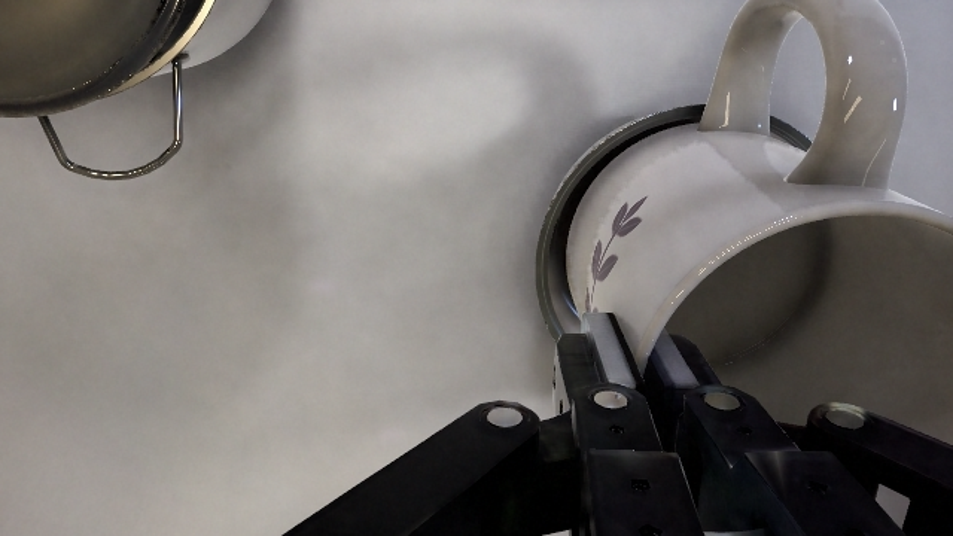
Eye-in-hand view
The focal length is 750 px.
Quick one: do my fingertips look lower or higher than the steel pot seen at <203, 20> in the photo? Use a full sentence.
In the photo, the fingertips appear lower than the steel pot seen at <203, 20>.

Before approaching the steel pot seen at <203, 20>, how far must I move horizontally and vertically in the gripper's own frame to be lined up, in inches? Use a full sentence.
Aligning the claw with the steel pot seen at <203, 20> in the gripper frame takes 3.6 in left and 2.8 in up.

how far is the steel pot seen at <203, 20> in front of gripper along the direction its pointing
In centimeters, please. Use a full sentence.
For the fingertips to be even with the steel pot seen at <203, 20>, the arm must advance 2.2 cm.

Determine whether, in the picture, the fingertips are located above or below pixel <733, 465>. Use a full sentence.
In the picture, the fingertips are above pixel <733, 465>.

